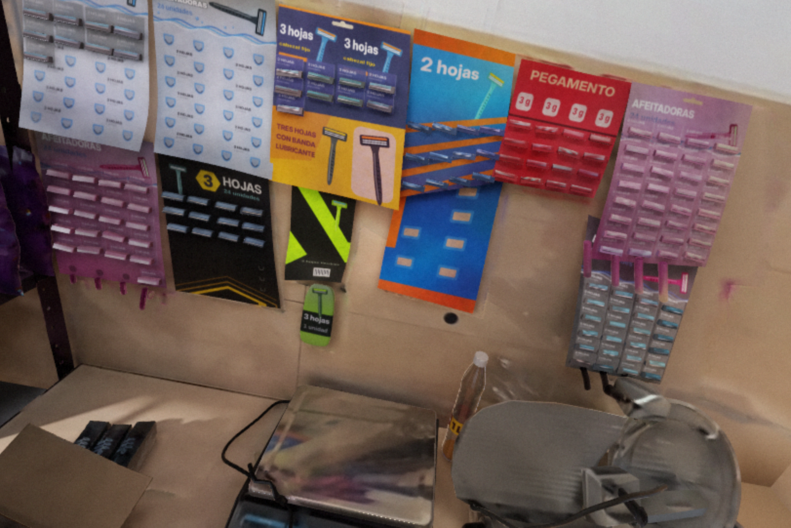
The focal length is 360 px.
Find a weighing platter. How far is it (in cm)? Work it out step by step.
Location: (354, 477)
Edge pixels: (271, 439), (434, 472)
Size in pixels = sqrt((434 - 271)^2 + (472 - 439)^2) = 166 px
True size: about 33.0 cm
Distance = focal length * true size / size in pixels = 360 * 33.0 / 166 = 71.6 cm
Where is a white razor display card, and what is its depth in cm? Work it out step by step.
Location: (95, 47)
Edge pixels: (23, 46), (148, 45)
Size in pixels = sqrt((148 - 23)^2 + (46 - 45)^2) = 125 px
True size: about 21.3 cm
Distance = focal length * true size / size in pixels = 360 * 21.3 / 125 = 61.3 cm
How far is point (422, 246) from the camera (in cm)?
73.9
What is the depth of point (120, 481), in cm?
53.5
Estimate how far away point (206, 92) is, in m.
0.64
